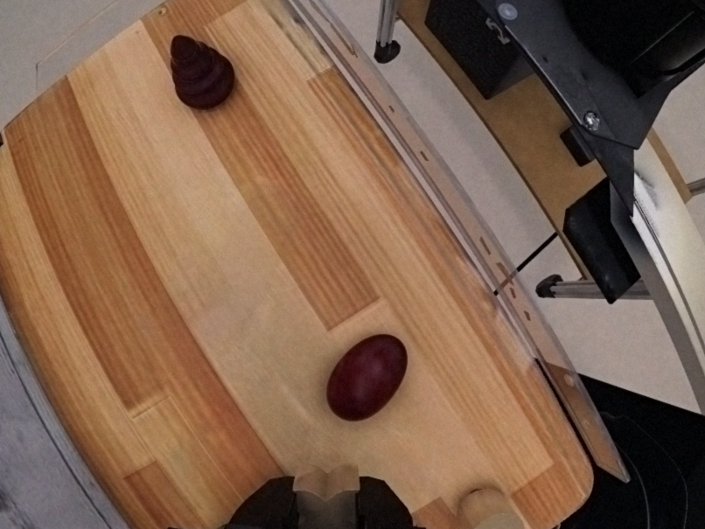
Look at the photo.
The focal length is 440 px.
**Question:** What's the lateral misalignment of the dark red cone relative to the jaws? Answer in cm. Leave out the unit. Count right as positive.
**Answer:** -6.1

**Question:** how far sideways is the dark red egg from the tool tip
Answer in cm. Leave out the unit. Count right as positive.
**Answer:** 1.6

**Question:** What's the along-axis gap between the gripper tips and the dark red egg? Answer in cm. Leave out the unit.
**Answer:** 4.1

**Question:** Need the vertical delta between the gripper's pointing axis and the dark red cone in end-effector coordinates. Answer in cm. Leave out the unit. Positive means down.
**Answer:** -18.6

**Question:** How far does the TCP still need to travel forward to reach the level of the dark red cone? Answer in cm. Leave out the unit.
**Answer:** 2.2

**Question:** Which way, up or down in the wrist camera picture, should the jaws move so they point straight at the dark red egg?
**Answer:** up

